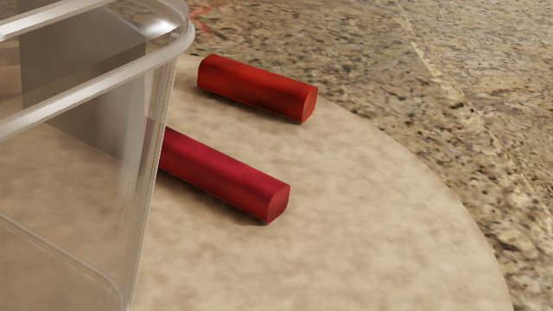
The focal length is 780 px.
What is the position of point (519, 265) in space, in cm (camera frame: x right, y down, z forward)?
(11.1, 5.0, 35.5)

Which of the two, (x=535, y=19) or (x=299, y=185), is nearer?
(x=299, y=185)

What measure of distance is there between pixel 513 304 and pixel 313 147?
0.13m

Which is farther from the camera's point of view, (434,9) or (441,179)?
(434,9)

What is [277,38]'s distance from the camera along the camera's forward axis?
1.766ft

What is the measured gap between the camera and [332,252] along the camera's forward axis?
34.0cm

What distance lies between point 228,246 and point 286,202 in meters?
0.04

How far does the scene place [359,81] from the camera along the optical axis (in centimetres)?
49.6

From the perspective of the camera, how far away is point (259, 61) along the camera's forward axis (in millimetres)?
503

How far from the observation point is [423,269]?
0.34m

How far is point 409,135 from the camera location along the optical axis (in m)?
0.45

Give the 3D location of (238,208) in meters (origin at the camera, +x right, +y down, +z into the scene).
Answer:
(-0.018, 0.024, 0.359)

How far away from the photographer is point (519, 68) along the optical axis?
839 millimetres

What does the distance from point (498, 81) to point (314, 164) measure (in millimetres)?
462

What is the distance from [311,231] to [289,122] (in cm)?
9.7

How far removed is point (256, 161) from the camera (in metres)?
0.39

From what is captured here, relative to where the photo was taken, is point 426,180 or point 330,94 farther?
point 330,94
